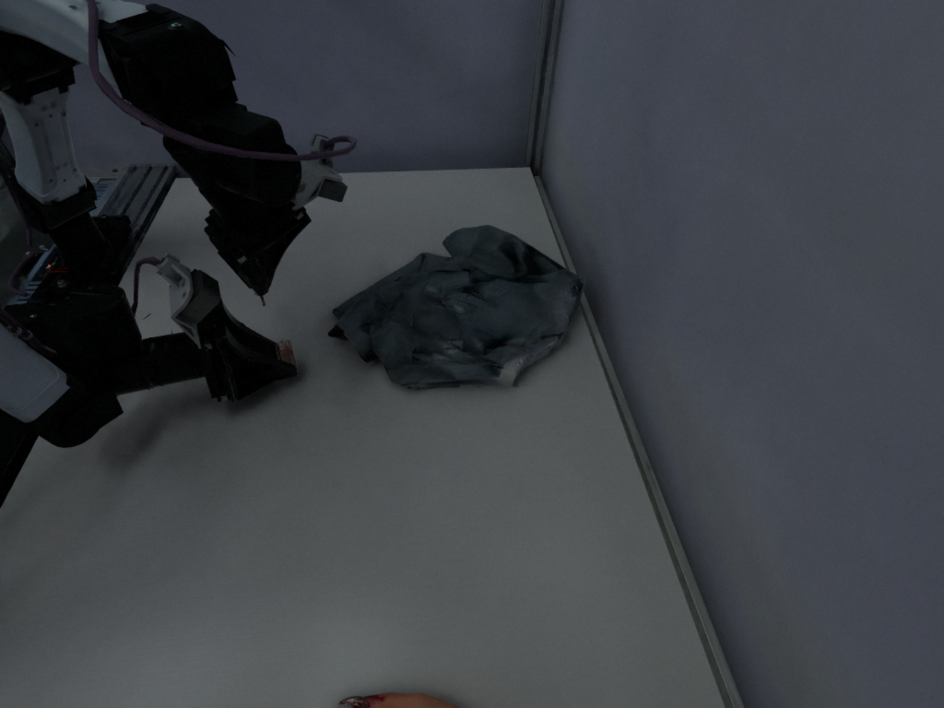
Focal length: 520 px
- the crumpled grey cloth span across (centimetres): 30.0
